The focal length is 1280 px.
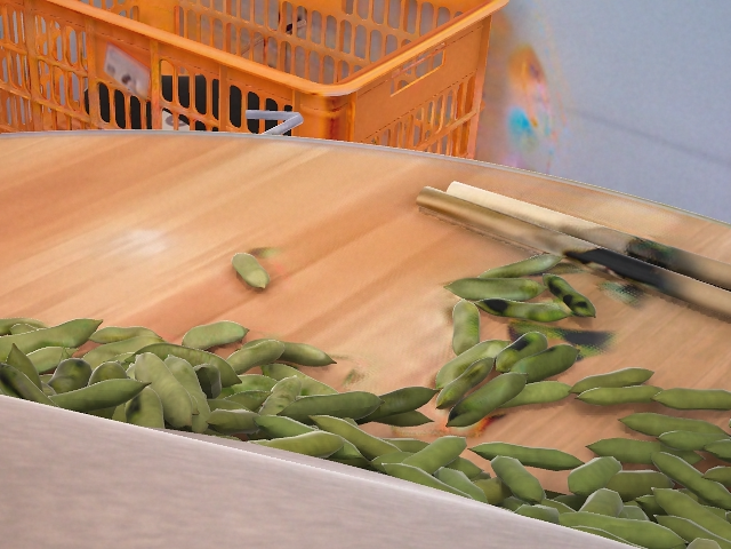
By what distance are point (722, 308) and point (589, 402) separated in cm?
11.5

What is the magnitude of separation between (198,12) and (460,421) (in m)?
0.94

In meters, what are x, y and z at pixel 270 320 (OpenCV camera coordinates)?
(-0.046, 0.022, 0.619)

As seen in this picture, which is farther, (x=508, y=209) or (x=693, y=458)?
(x=508, y=209)

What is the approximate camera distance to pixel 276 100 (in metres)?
1.01

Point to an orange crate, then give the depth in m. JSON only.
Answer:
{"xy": [369, 110], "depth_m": 1.045}

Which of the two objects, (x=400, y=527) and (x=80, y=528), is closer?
(x=80, y=528)

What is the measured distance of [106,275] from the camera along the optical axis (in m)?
0.64

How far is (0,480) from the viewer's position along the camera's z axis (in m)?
0.25

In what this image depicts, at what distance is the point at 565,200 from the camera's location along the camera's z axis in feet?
2.41

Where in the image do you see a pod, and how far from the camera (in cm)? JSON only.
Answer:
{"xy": [219, 334], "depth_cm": 59.5}

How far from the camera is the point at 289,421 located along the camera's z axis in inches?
18.76

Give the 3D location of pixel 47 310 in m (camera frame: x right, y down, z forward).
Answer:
(-0.152, 0.017, 0.614)

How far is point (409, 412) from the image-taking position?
53.7 cm

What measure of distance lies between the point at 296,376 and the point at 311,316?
0.07 m

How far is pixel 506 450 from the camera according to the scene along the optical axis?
0.51 meters

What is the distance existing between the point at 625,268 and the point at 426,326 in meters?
0.12

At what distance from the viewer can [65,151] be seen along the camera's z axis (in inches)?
29.31

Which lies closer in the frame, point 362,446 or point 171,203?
point 362,446
